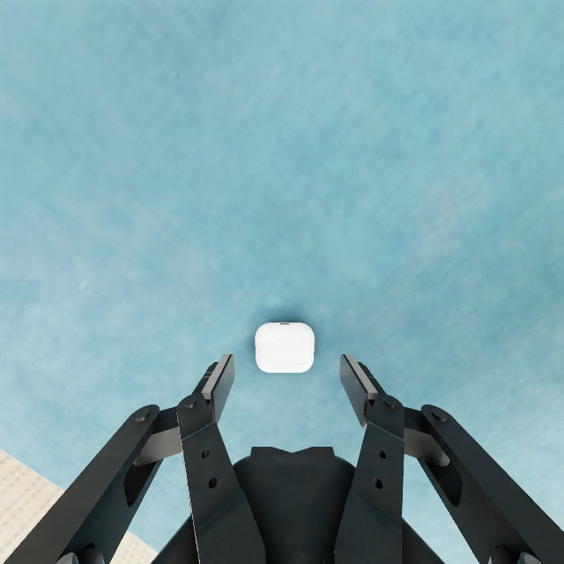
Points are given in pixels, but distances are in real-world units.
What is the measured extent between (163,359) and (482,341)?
0.318 meters

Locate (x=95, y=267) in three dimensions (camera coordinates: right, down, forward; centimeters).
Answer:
(-16.9, -1.3, 15.5)

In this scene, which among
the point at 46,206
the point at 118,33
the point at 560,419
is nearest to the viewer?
the point at 118,33

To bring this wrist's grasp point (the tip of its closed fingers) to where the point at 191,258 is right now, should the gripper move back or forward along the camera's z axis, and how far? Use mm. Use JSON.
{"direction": "forward", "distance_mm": 22}

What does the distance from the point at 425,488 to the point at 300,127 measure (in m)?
0.404

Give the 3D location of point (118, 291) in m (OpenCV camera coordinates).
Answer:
(-0.152, 0.009, 0.159)

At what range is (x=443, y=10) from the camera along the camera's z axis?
0.406ft

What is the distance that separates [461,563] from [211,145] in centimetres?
56.9

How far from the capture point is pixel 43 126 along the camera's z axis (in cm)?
13.5

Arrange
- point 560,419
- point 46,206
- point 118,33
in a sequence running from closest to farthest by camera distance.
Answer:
point 118,33 → point 46,206 → point 560,419

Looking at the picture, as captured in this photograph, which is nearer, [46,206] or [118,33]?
[118,33]

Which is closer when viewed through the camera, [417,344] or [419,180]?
[419,180]

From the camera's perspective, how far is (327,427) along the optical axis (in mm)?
186

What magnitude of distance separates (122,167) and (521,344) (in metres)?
0.401

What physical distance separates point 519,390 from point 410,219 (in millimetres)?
220

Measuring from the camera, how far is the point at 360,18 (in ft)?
0.408

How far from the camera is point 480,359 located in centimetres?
17.3

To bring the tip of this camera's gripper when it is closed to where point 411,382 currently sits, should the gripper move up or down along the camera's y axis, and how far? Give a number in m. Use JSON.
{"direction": "down", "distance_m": 0.042}

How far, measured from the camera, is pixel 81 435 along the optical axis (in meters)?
0.186

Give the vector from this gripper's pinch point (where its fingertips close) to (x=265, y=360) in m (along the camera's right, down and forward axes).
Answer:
(-0.018, 0.007, 0.016)

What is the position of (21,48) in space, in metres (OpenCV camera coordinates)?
(-0.192, -0.172, 0.126)

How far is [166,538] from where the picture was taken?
21.4 cm

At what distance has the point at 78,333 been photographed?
166mm

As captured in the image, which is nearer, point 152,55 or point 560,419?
point 152,55

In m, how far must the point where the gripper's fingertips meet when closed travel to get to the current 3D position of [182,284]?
0.115

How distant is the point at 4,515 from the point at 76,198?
0.902 m

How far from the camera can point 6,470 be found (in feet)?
1.555
